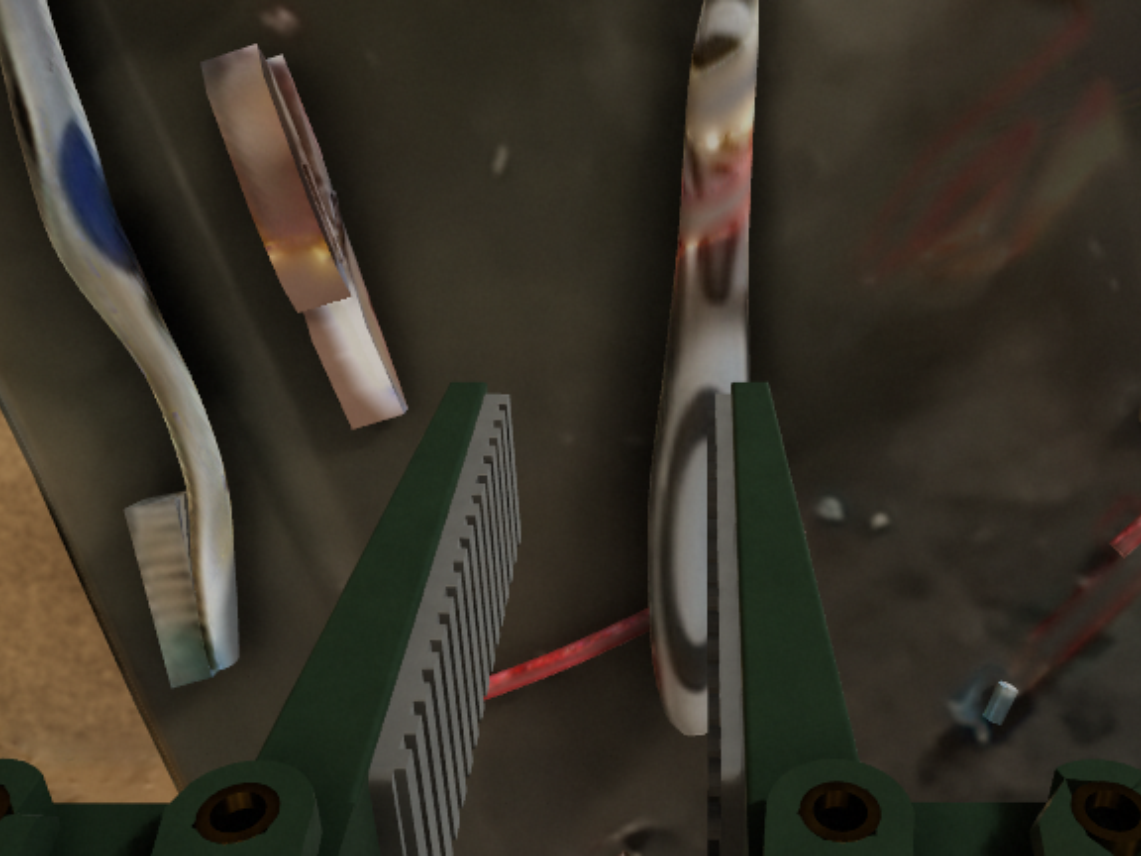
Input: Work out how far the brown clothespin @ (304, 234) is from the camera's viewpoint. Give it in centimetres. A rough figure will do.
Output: Estimated at 20 centimetres.
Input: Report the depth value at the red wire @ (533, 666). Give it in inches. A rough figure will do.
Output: Its depth is about 9 inches.
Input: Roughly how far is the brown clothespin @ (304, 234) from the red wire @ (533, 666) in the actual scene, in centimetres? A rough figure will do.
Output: roughly 8 centimetres
